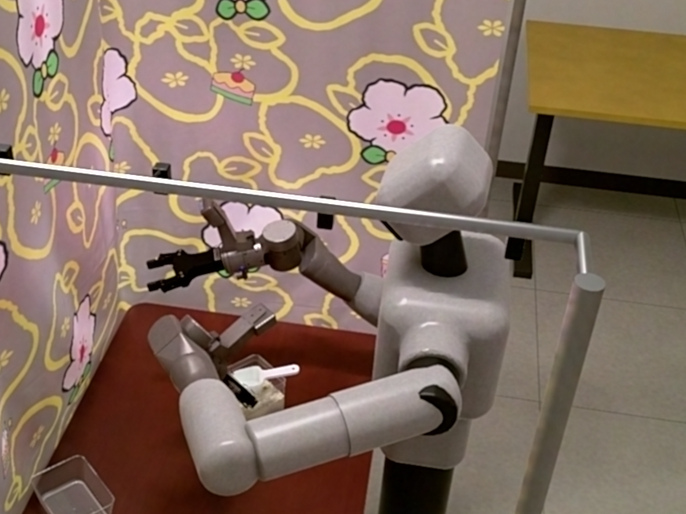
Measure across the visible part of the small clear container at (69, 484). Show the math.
Actual span ≈ 10.6 cm
Edges: (48, 513), (100, 479)
Span in pixels = sqrt((100 - 48)^2 + (513 - 479)^2) = 62 px
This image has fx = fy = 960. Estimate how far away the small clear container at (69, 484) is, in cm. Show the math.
Depth = focal length * actual span / span in pixels = 960 * 10.6 / 62 = 164.1 cm
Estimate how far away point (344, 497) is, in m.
1.77
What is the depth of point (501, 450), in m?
2.88
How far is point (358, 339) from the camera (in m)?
2.14
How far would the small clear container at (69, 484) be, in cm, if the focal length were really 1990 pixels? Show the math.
Depth = focal length * actual span / span in pixels = 1990 * 10.6 / 62 = 340.2 cm
